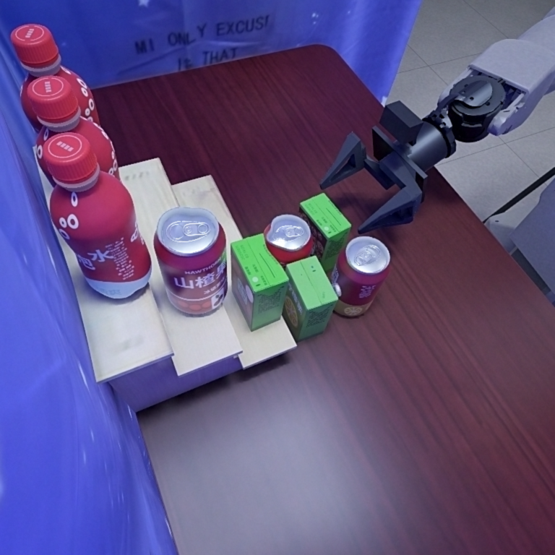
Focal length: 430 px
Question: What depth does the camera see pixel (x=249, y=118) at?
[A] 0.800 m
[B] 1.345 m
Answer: [A] 0.800 m

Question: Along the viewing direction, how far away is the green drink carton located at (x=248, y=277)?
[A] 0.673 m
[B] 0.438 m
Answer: [B] 0.438 m

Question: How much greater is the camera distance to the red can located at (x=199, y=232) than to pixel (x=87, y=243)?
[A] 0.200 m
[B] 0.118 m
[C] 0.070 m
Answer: [C] 0.070 m

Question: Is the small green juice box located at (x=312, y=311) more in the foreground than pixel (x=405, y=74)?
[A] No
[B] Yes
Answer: [B] Yes

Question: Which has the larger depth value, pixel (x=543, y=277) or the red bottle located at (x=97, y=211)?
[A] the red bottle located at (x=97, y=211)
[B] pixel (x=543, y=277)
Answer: [B] pixel (x=543, y=277)

